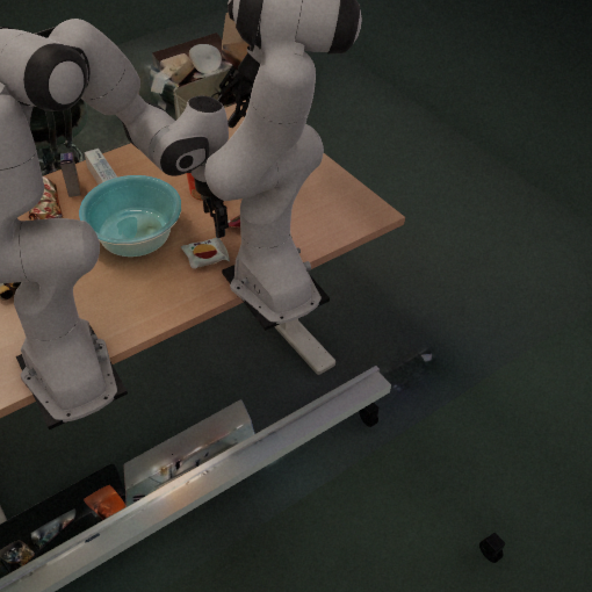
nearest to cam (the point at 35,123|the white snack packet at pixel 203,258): the white snack packet at pixel 203,258
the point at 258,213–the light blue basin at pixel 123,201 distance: 1.6 ft
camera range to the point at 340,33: 4.2 ft
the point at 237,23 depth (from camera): 4.2 ft
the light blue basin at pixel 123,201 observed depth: 6.3 ft
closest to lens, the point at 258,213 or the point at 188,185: the point at 258,213
